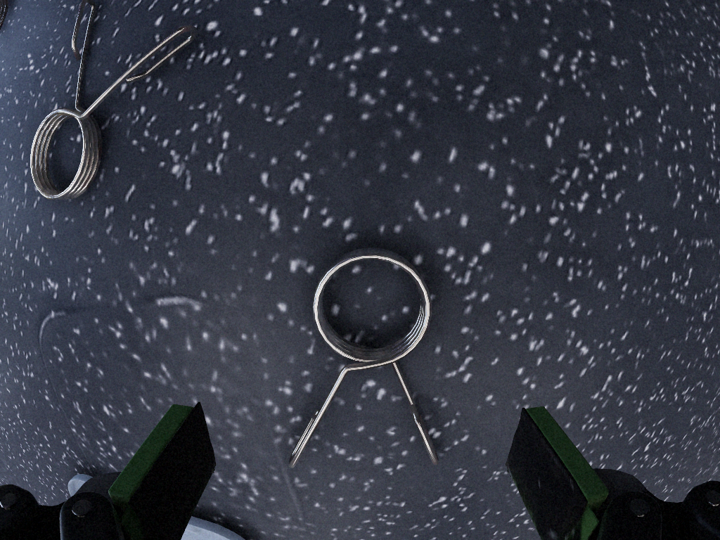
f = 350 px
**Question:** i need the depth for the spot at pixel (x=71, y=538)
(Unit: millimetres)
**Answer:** 31mm.

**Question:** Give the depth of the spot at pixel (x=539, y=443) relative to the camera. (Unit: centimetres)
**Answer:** 6.8cm.

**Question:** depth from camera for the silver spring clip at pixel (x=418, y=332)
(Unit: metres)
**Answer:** 0.168m.

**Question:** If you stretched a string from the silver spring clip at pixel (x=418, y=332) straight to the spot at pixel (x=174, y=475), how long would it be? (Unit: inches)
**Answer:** 5.1in.

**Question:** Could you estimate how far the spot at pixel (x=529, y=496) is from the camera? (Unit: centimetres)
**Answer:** 6.8cm.

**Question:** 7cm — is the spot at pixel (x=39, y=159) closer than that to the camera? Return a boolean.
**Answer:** False

